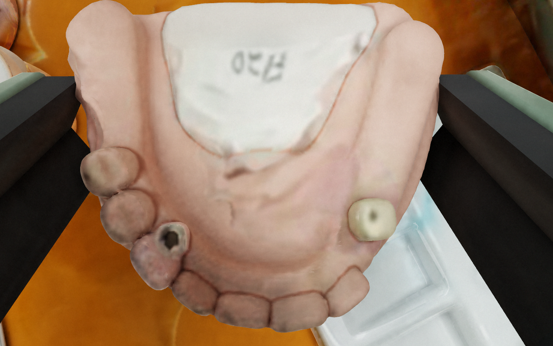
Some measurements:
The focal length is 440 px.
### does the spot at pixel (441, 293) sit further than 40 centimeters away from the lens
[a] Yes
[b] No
[b] No

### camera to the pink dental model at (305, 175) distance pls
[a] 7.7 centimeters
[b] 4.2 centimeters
[a] 7.7 centimeters

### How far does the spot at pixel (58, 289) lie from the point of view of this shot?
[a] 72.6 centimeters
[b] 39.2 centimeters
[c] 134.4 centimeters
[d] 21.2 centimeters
[d] 21.2 centimeters

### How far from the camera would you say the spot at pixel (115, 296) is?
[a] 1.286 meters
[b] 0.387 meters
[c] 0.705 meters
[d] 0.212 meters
[d] 0.212 meters

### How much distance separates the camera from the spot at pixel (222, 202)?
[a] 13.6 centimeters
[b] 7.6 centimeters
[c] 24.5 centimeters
[b] 7.6 centimeters

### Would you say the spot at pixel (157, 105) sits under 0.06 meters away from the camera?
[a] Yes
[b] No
[b] No

